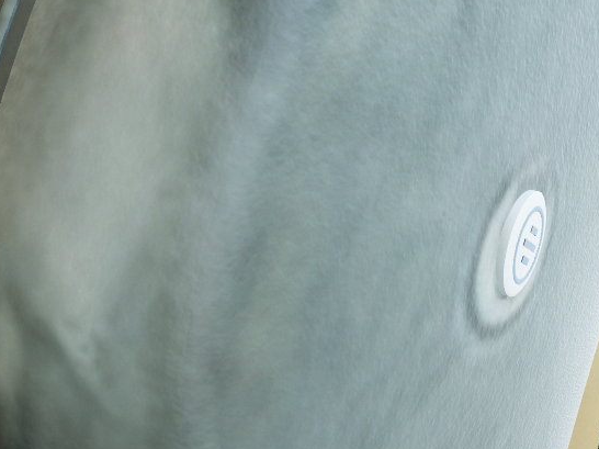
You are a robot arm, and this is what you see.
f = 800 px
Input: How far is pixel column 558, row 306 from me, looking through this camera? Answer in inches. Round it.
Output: About 7 in
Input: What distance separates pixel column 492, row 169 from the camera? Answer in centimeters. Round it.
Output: About 14 cm
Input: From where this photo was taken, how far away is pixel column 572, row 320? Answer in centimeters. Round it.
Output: About 20 cm
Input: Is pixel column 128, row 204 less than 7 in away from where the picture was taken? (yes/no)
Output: Yes
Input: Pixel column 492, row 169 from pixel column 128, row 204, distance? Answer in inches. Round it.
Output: About 3 in
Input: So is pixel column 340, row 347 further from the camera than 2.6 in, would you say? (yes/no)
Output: Yes
